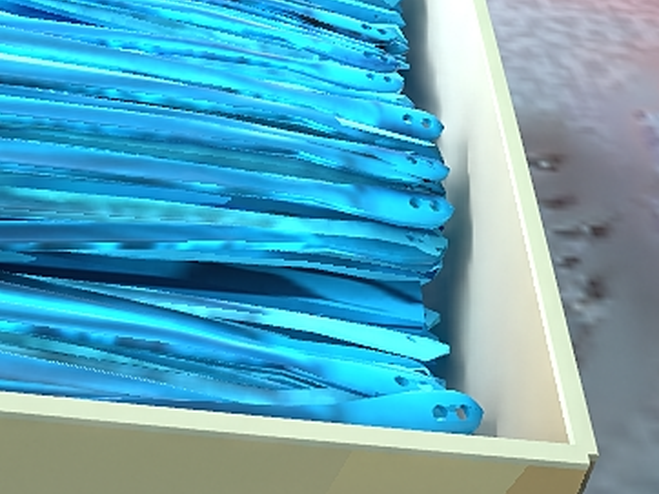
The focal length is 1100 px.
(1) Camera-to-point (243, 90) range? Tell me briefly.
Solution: 26.0 centimetres, roughly.
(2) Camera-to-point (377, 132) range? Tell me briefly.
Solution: 26.6 centimetres, roughly.
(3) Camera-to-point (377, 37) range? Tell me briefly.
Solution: 34.3 centimetres, roughly.
